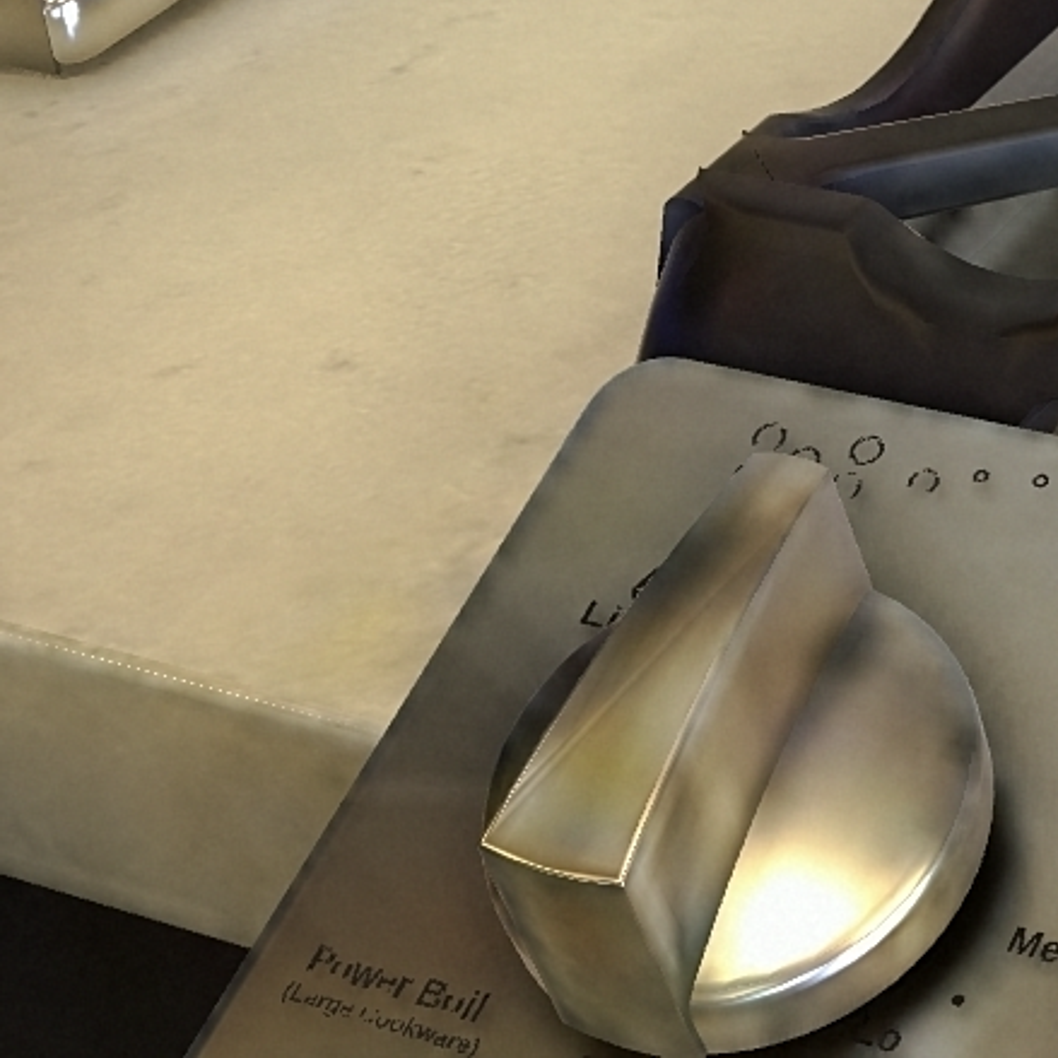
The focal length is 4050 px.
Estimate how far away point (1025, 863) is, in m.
0.398
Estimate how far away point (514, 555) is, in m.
0.441
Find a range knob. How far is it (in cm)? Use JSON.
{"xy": [767, 808], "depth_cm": 39.0}
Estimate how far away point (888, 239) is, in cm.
45.7
